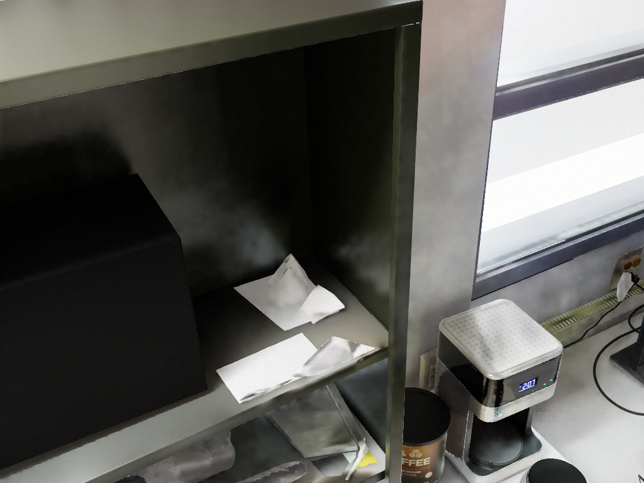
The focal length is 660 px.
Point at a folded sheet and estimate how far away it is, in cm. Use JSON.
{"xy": [243, 373], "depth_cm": 102.8}
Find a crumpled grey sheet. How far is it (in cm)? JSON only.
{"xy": [283, 295], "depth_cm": 115.4}
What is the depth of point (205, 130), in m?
1.05
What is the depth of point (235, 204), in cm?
114.2
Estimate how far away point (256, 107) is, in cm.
107.2
